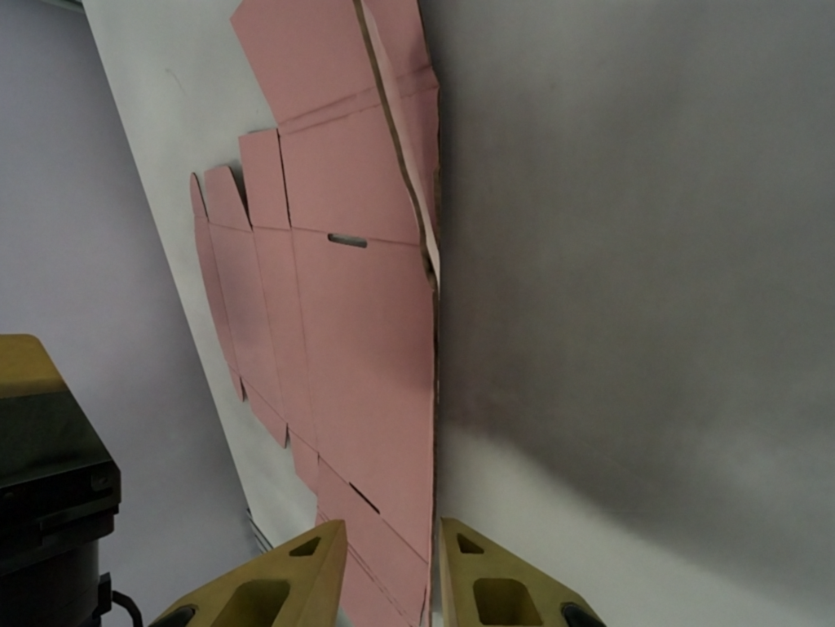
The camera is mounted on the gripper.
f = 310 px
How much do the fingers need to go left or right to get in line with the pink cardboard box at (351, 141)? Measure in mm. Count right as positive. -17
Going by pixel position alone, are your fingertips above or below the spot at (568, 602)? above
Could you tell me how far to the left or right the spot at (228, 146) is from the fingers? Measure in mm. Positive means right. -108
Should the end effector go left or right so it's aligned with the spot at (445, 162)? right
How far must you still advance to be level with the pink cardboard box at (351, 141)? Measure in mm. 60
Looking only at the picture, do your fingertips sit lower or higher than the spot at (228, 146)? lower
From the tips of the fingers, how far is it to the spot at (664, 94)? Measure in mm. 116
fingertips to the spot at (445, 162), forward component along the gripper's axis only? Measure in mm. 38
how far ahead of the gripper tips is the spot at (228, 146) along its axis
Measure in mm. 149
